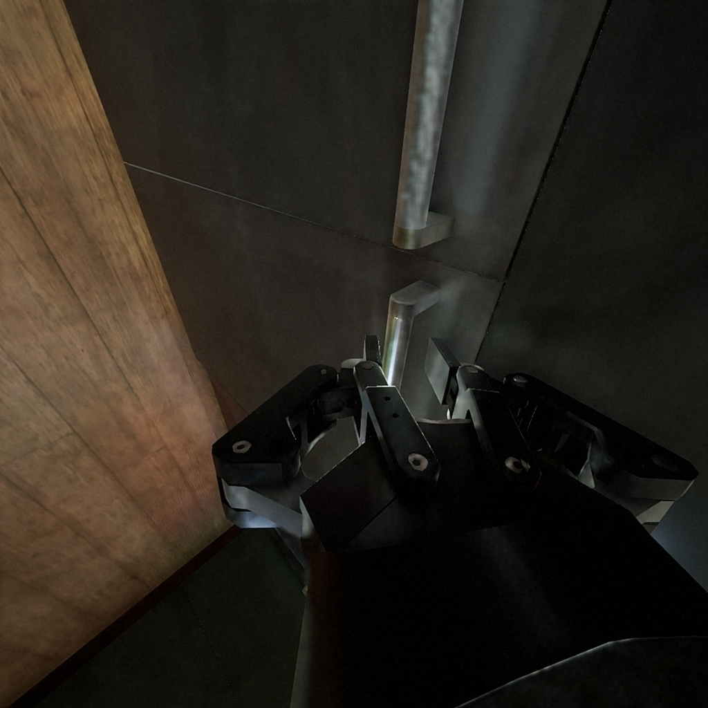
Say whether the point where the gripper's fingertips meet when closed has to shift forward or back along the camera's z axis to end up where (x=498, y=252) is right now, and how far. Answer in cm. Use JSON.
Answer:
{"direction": "back", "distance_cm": 3.6}

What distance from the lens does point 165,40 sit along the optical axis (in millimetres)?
249

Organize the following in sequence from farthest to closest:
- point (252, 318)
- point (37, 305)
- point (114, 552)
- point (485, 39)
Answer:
1. point (114, 552)
2. point (37, 305)
3. point (252, 318)
4. point (485, 39)

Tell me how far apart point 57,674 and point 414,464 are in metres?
1.664

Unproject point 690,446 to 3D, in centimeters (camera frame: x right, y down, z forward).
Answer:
(13.2, 3.7, 11.5)

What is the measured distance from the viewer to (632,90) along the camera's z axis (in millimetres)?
89

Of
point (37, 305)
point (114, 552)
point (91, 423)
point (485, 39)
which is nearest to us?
point (485, 39)

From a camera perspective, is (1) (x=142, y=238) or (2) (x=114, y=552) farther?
(2) (x=114, y=552)

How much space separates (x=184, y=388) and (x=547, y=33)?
0.950m

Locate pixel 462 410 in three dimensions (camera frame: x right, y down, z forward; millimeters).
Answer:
(41, 22, 112)

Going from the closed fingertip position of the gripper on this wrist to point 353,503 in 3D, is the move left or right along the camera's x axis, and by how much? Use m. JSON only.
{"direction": "left", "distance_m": 0.028}

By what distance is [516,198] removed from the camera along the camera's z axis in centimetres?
12.2

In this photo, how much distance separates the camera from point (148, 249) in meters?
0.630

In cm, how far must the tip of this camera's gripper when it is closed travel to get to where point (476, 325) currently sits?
4.3

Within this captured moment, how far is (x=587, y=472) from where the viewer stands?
0.092 metres

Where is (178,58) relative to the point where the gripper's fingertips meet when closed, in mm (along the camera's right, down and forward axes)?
(-176, -248, 75)

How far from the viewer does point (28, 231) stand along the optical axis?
49.7 centimetres

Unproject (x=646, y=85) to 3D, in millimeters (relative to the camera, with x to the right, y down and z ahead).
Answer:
(87, -80, 87)

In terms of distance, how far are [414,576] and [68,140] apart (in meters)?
0.758

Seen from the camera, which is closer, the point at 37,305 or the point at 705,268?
the point at 705,268

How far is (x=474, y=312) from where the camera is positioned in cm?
15.6

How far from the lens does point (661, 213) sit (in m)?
0.096

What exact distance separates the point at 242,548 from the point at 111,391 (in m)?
0.828

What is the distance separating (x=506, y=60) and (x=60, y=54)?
0.692 metres

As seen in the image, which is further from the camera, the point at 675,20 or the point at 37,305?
the point at 37,305

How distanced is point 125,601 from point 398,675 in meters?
1.572

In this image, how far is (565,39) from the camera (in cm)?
9.5
